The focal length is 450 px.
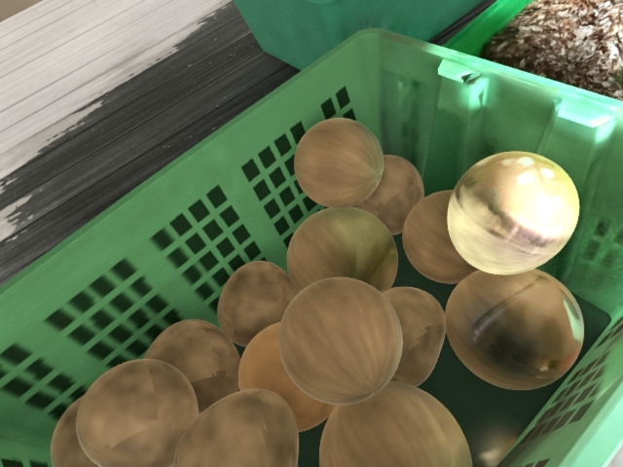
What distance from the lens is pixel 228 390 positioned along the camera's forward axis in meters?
0.463

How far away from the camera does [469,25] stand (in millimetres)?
747

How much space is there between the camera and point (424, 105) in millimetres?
514

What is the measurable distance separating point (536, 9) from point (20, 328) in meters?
0.879

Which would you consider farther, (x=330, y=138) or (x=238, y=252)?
(x=238, y=252)

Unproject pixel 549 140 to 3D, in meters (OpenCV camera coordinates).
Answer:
(0.214, -0.084, 0.406)

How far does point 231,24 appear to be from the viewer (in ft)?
3.538

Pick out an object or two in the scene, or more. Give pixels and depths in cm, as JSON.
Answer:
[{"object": "glossy brown ball", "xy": [516, 350], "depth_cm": 38.4}, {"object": "shiny pale-gold ball", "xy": [512, 189], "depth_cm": 36.5}]

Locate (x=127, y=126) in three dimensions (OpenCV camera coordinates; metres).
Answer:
(-0.375, -0.217, 0.917)

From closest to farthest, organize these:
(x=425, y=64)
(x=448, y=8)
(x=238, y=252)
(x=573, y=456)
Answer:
(x=573, y=456), (x=425, y=64), (x=238, y=252), (x=448, y=8)

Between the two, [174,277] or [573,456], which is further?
[174,277]

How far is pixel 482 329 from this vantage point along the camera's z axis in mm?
399

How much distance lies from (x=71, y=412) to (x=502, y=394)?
42.3 cm

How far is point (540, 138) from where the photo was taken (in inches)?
16.64

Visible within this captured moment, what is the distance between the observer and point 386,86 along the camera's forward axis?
545 millimetres

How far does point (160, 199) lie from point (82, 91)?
2.549 ft

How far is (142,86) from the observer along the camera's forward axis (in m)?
1.002

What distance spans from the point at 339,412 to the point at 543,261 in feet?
0.708
